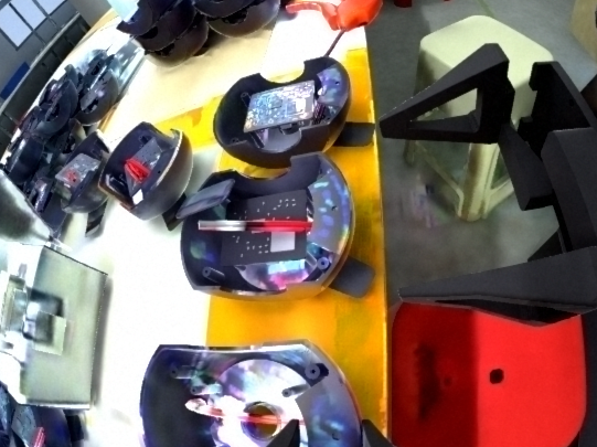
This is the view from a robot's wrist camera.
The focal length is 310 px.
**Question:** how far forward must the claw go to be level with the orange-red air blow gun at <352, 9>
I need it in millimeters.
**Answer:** 192 millimeters

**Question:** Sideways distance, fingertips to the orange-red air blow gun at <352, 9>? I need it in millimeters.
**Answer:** right: 22 millimeters

